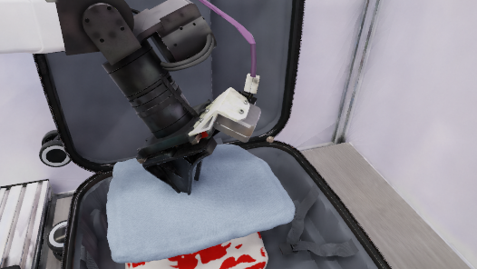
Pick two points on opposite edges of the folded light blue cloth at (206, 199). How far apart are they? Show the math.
Actual size: about 24.7 cm
Opposite edges: (107, 215), (282, 187)
Size in the image = sqrt((282 - 107)^2 + (215 - 187)^2) = 177 px
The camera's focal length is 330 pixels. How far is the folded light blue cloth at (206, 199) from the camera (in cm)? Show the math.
Distance from the camera = focal length * actual size / size in the image = 330 * 24.7 / 177 = 46.1 cm
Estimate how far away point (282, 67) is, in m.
0.640
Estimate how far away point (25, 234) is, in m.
0.608
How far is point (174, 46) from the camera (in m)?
0.362
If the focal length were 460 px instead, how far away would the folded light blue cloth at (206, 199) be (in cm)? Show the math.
Distance from the camera = focal length * actual size / size in the image = 460 * 24.7 / 177 = 64.2 cm
